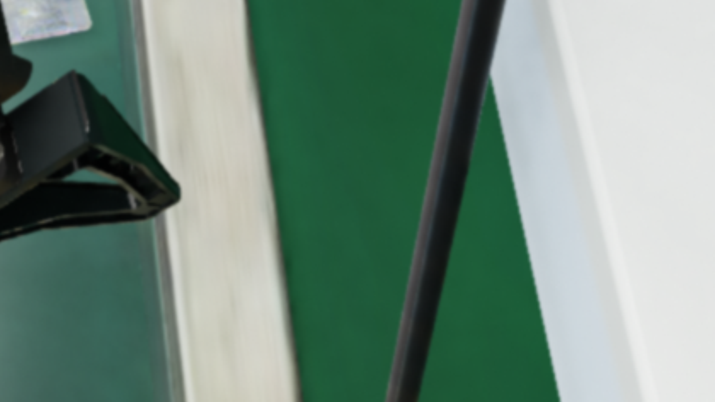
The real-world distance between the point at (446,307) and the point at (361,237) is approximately 4.5 centimeters.
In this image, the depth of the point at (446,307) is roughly 86.7 centimeters.
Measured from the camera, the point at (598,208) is 29.1 centimeters away.
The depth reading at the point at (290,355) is 83.4 centimeters.
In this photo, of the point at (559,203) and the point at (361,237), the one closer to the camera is the point at (559,203).
